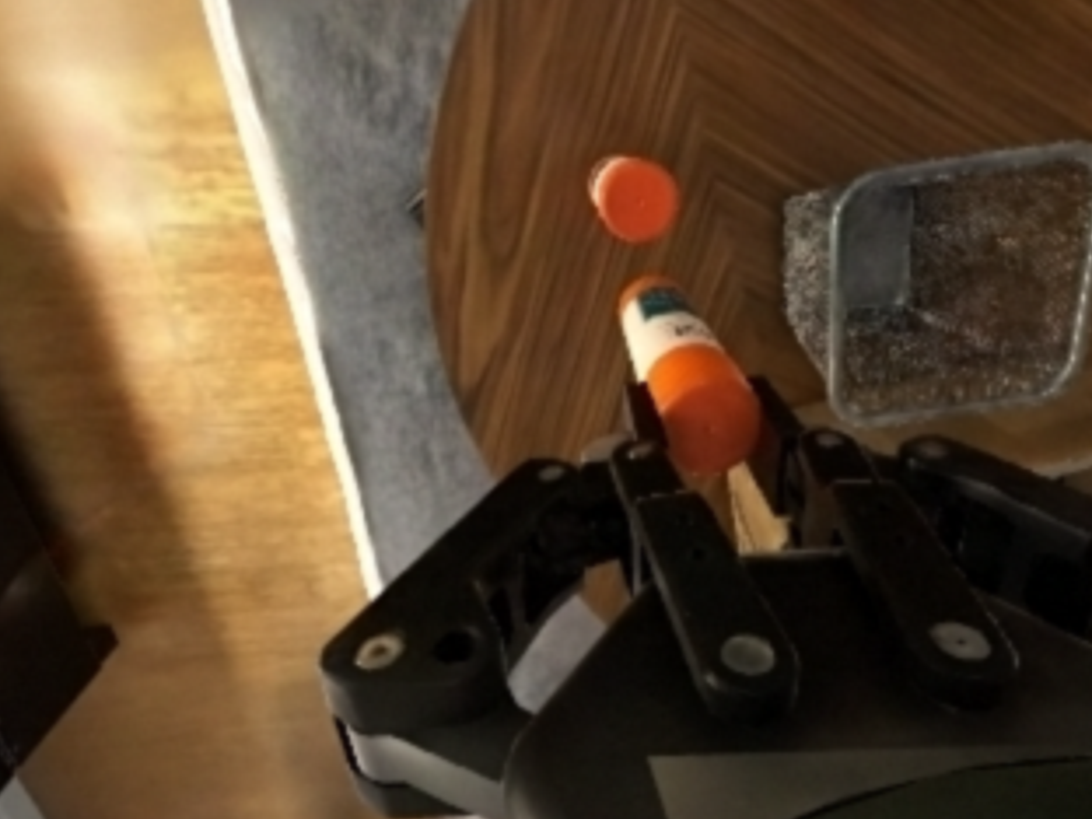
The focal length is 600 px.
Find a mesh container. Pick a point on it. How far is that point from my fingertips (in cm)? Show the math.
Where the fingertips would meet: pixel (694, 412), depth ≈ 17.0 cm
Mesh container: pixel (838, 257), depth ≈ 21.7 cm
Ahead = object depth − fingertip depth = 21.7 − 17.0 = 4.7 cm
Right of the fingertips ≈ 5.9 cm
Down from the fingertips ≈ -5.5 cm
Total distance = √(ahead² + right² + down²) = √(4.7² + 5.9² + (-5.5)²) = 9.3 cm
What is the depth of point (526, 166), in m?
0.30
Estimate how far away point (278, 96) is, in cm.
71.0
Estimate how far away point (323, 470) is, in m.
1.42
